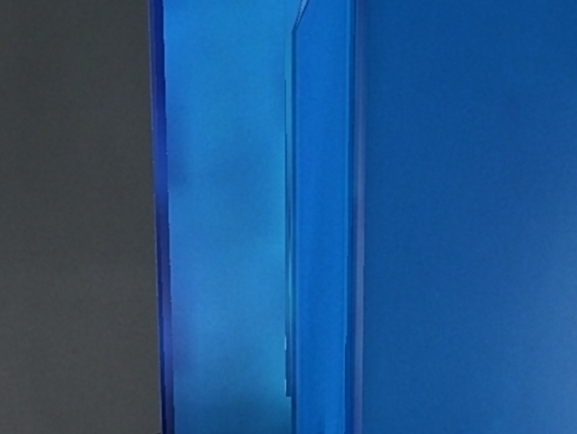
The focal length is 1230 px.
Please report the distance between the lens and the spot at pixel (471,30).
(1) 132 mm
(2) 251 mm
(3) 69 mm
(2)
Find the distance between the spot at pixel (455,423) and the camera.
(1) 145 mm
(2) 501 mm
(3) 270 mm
(3)
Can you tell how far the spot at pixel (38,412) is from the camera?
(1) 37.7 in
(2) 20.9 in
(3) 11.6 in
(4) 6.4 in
(3)
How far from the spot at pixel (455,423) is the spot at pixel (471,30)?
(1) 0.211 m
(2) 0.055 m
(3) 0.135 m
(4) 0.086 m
(4)
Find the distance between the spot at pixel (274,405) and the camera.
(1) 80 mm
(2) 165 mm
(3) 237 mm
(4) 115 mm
(4)
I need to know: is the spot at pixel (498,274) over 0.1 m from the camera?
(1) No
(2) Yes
(2)
